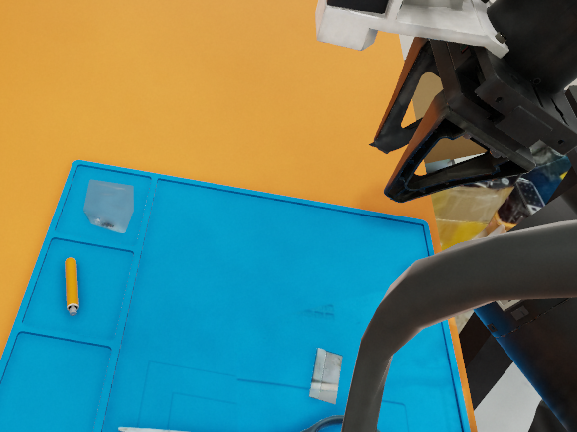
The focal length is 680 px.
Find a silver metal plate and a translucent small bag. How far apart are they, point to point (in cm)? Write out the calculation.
Silver metal plate: at (327, 364), depth: about 45.6 cm
Translucent small bag: at (113, 204), depth: about 53.5 cm
Offset in the image plane: about 18.6 cm
Depth offset = 53.5 - 45.6 = 7.9 cm
Total distance = sqrt(offset in the image plane^2 + depth offset^2) = sqrt(18.6^2 + 7.9^2) = 20.2 cm
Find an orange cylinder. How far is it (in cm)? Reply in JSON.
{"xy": [70, 291], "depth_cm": 46.4}
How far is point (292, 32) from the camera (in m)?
0.776
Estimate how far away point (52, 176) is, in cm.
55.8
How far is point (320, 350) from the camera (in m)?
0.464
